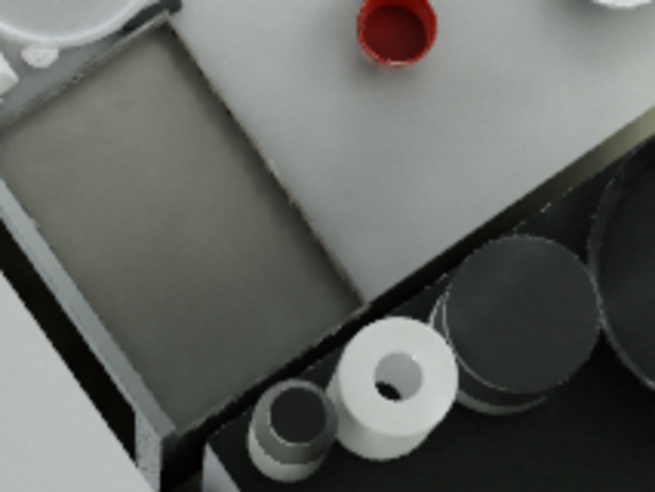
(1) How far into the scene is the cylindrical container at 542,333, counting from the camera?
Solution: 321 cm.
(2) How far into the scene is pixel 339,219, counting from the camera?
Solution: 433 cm.
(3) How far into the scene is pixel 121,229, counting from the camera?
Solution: 431 cm.
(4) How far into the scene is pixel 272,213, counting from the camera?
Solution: 432 cm.
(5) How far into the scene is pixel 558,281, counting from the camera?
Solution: 322 cm.
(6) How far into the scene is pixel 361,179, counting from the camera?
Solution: 433 cm.
